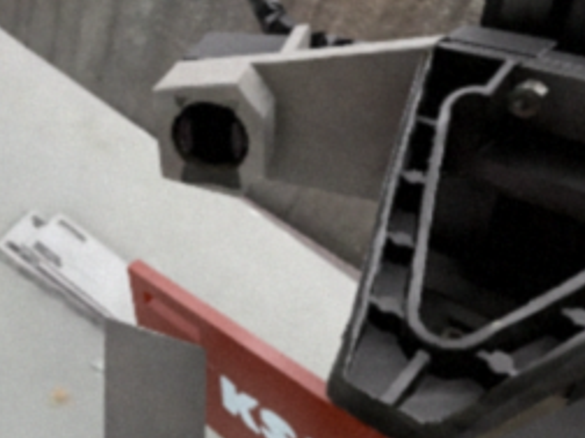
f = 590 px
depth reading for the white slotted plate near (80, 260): 242 millimetres
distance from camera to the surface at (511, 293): 139 millimetres
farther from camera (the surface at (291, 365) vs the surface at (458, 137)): The surface at (458, 137)
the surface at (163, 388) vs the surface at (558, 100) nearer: The surface at (163, 388)
